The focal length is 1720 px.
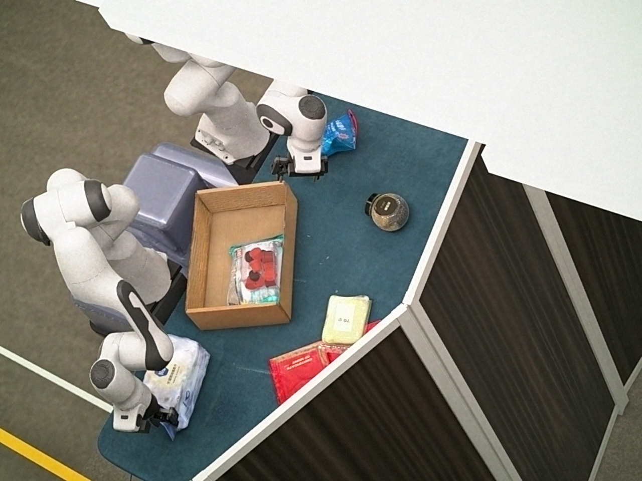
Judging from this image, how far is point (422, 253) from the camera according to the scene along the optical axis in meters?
4.52

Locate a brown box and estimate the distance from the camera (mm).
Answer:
(209, 276), 4677 mm

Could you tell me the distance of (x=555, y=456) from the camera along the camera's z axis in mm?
4450

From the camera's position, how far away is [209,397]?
14.795 ft

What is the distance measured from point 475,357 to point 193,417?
3.406 feet

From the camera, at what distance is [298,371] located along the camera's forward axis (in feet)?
14.63

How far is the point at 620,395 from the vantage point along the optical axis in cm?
486.6

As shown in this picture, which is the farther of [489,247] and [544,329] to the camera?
[544,329]

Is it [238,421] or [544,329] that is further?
[238,421]

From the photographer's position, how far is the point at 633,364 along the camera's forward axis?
192.12 inches

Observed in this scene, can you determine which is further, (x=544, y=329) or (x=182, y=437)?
(x=182, y=437)

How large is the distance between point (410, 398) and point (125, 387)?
35.31 inches

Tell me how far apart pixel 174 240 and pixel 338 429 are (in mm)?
1498

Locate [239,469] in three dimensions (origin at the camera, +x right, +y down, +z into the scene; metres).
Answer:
(-0.157, 0.443, 3.333)

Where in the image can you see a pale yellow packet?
(346, 315)

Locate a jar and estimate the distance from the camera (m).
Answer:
(388, 207), 4.528 m

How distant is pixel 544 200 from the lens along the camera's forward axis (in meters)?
3.88

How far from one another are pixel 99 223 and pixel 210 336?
1.586ft

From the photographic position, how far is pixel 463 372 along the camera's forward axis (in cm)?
367.8

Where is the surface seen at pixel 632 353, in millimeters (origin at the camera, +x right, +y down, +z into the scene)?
(872, 318, 4832)
